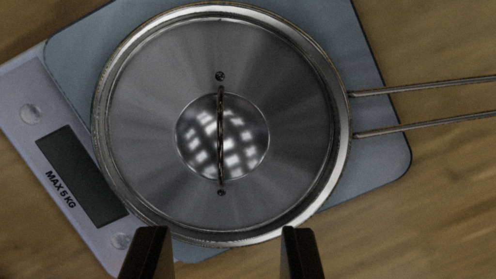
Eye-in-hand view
Operator: Lining up with the small steel pan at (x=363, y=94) — what's the left/right and up/down move for the gripper?
Robot: Right by 2.2 inches, up by 0.4 inches.
Operator: What left/right and up/down correction puts the spot at (x=84, y=55) dead ahead of the jaws?
Robot: Left by 3.0 inches, up by 0.9 inches.
Operator: Tell me how much farther the gripper must advance to line up with the steel lid.
Robot: 4.2 inches.
Operator: Could you tell me how far to the left or right the steel lid is from the fingers?
Robot: Left by 0.4 inches.
Operator: To get my fingers lined up with the spot at (x=466, y=160), which way and how far do I move sideways?
Robot: Right by 5.4 inches.
